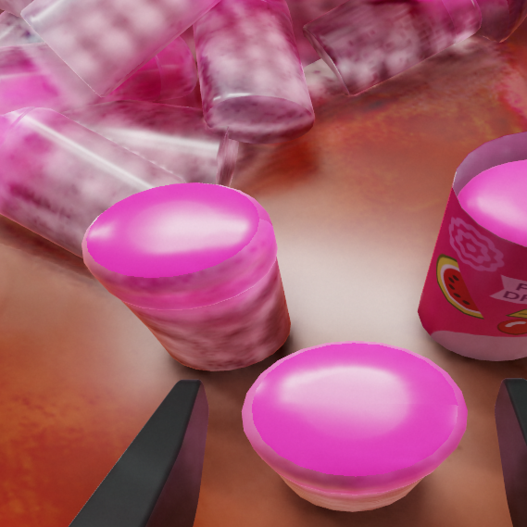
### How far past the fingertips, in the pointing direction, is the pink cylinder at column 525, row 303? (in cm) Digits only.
2.3

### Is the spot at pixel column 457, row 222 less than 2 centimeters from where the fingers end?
no

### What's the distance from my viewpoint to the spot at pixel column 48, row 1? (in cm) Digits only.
16.2

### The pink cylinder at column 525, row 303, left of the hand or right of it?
right

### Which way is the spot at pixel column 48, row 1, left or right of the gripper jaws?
left

